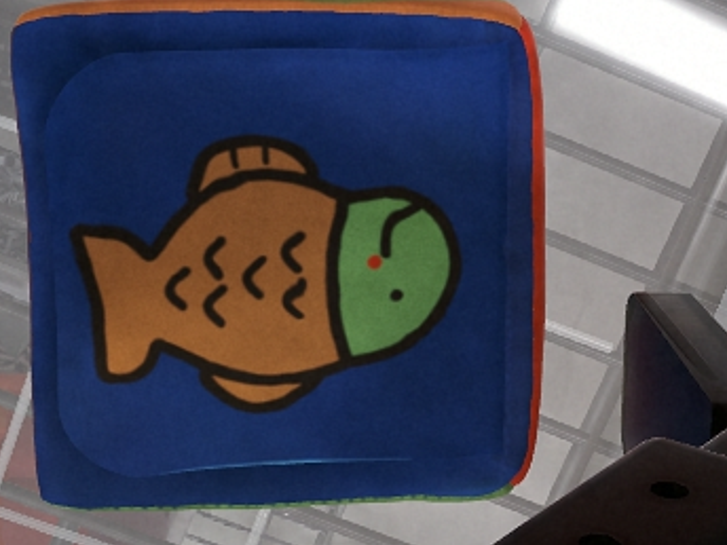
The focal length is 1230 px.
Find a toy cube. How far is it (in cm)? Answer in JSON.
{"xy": [299, 241], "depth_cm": 17.7}
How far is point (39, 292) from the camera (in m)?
0.184
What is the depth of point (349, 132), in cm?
17.6
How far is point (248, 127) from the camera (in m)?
0.176
